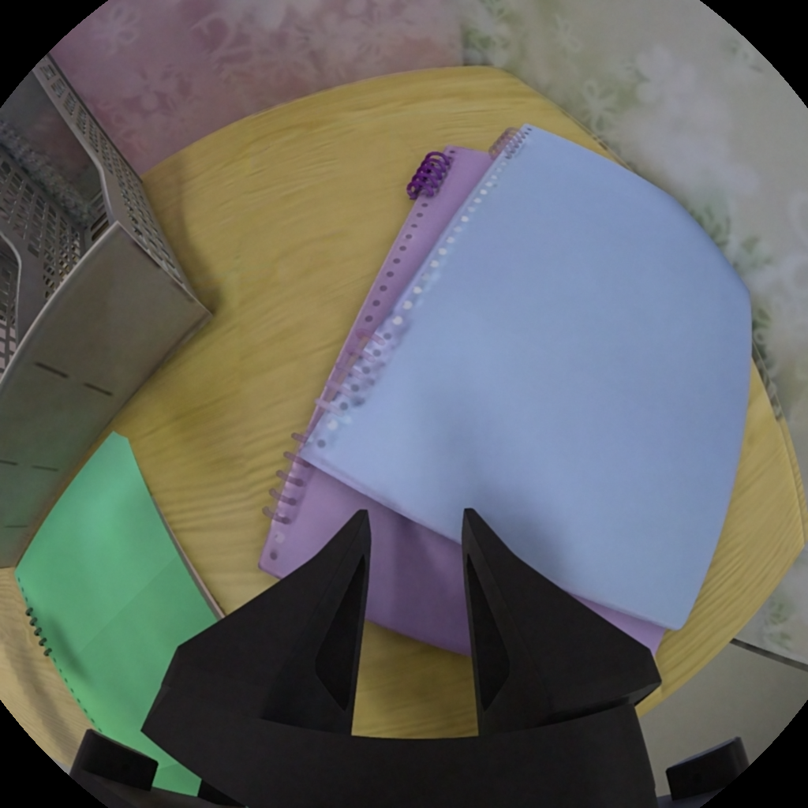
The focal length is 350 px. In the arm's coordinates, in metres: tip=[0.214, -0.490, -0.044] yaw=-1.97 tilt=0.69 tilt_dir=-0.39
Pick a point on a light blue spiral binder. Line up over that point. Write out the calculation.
Light blue spiral binder: at (525, 397)
Going straight down, the gripper lands at: (417, 516)
Offset right in the image ≈ 0.049 m
Offset up in the image ≈ 0.050 m
Image right, in the arm's axes = (cos(yaw), sin(yaw)) = (cos(-1.97), sin(-1.97)) = (-0.389, -0.921)
Image up, in the arm's axes = (-sin(yaw), cos(yaw)) = (0.921, -0.389)
Move = offset right × image right + offset up × image up = 0.049 × (-0.389, -0.921) + 0.050 × (0.921, -0.389) = (0.027, -0.065) m
New position = tip + move = (0.214, -0.490) + (0.027, -0.065) = (0.241, -0.555) m
Length of the move = √(0.027² + (-0.065)²) = 0.070 m
Already lined up (within 0.02 m)? 0.070 ≥ 0.02, so no
